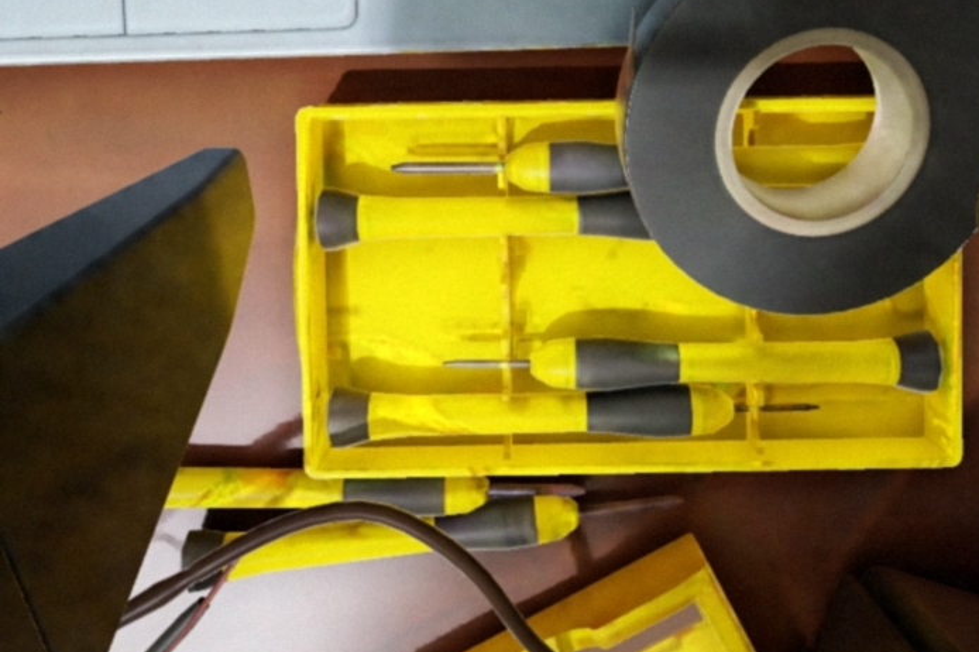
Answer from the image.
Robot: what's my move to the black cord in my own frame, on all axes in m? Leave out the unit. Positive means right and down and forward.
Answer: [-0.033, +0.088, +0.024]
how much to nudge the hand left or right for the screwdriver at pixel (679, 363)
(Unit: m) Leave out the unit. Use signs: + is right.
Answer: +0.020
Am I supposed to move up or down in my camera frame to point at the yellow screwdriver at pixel (515, 518)?
Answer: down
Do you need to move left to be aligned with the black electrical tape roll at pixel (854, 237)?
Answer: No.
